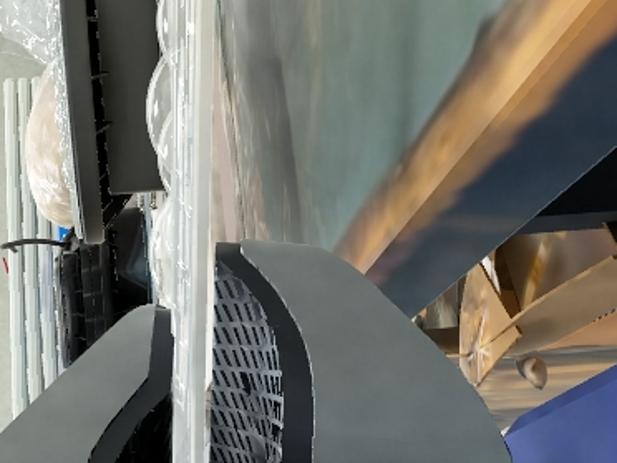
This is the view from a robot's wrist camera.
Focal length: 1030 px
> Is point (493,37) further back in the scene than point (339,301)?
Yes.
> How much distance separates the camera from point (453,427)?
Approx. 8.4 centimetres.
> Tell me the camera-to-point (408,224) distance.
Approx. 15.4 centimetres.
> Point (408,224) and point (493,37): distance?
Approx. 4.4 centimetres.
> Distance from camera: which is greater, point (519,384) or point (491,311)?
Point (519,384).
